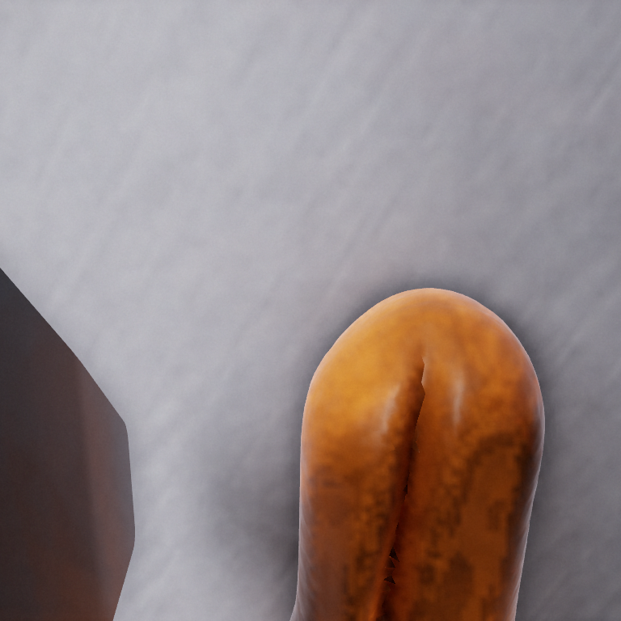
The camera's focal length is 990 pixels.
Prompt: Identify whether the point at x=79, y=120 is left or right of the gripper in the image.
Response: left

Prompt: In the image seen by the wrist camera, must the arm shift upward or downward to aim at the point at x=417, y=105?
Response: up

Prompt: From where this photo was taken, how far away is the point at x=79, y=120 (centimeters)?
Response: 8.2

Prompt: From the camera, how far is the point at x=417, y=105 (centimeters)?
Response: 8.2

Prompt: sideways offset the point at x=417, y=105 vs gripper
Give it in centimeters. Count right as positive.
Response: 0.2

